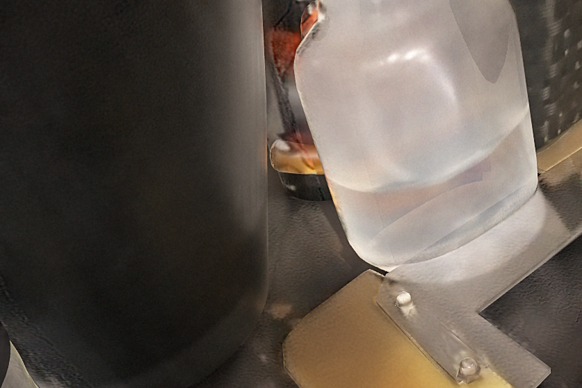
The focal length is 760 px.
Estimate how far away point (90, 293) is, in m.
0.219
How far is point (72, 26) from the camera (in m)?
0.164
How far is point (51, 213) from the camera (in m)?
0.193
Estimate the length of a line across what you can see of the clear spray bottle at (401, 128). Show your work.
Real size ~ 8.8 cm
Edge pixels: (313, 141), (529, 111)
Size in pixels = sqrt((529 - 313)**2 + (141 - 111)**2) = 218 px
